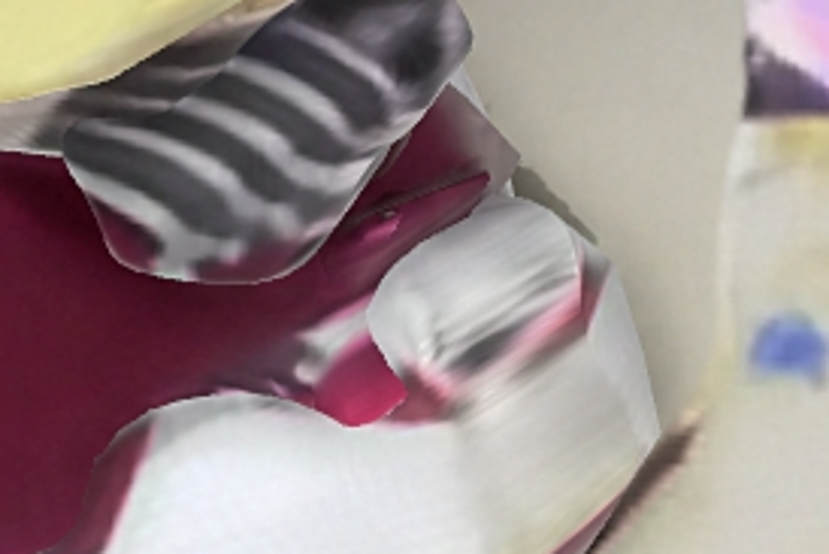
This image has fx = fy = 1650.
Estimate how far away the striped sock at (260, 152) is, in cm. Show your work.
True size ≈ 5.0 cm
Edge pixels: (105, 240), (471, 35)
Size in the image = √((471 − 105)² + (240 − 35)²) = 420 px
Distance = focal length × true size ÷ size in the image = 1650 × 5.0 ÷ 420 = 19.6 cm
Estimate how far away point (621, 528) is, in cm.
26.2
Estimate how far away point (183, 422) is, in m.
0.215
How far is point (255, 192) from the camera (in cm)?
19.4
